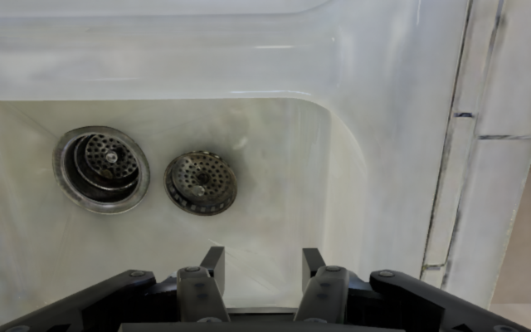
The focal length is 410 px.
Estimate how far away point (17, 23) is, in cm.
25.2
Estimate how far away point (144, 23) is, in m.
0.250
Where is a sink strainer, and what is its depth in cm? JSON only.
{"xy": [208, 183], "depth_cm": 46.9}
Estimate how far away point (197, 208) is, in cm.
47.9
